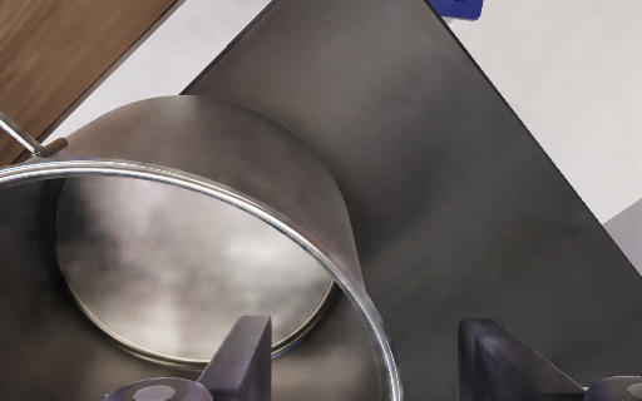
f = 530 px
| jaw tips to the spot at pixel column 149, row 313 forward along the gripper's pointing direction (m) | 0.06 |
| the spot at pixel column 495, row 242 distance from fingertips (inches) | 3 |
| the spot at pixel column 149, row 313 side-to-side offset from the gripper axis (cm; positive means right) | -6 |
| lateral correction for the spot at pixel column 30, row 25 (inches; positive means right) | -4 |
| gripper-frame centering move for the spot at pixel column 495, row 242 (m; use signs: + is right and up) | [0.04, 0.02] |
